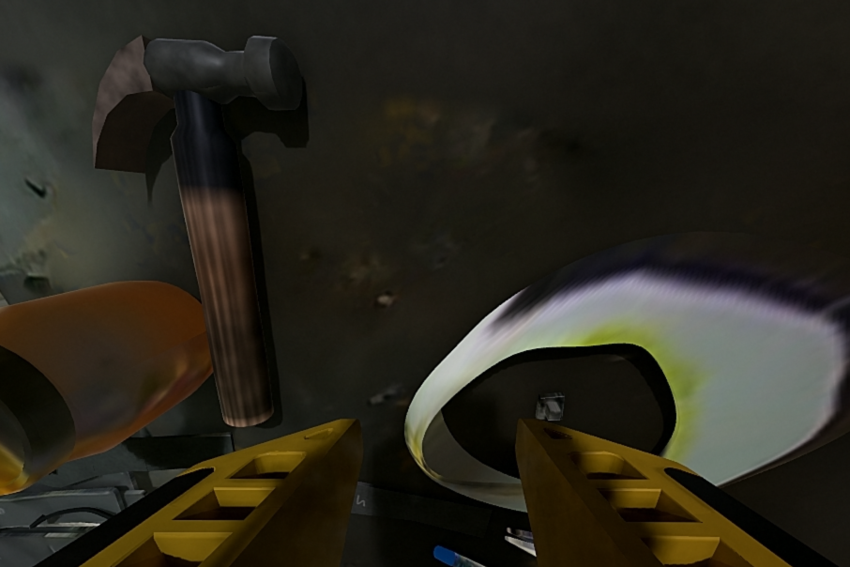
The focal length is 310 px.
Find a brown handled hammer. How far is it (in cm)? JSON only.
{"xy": [159, 84], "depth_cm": 13.4}
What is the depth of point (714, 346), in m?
0.162
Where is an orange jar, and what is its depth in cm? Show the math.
Pixel: (108, 375)
Endpoints: (62, 293), (149, 422)
Size in the image = sqrt((149 - 62)^2 + (422 - 293)^2) = 156 px
Physical size: about 6.9 cm
Distance = focal length * physical size / size in the image = 310 * 6.9 / 156 = 13.7 cm
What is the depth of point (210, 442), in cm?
21.1
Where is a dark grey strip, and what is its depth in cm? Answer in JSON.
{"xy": [440, 508], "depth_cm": 21.8}
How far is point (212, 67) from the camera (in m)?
0.131
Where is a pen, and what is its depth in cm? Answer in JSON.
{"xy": [457, 559], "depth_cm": 22.9}
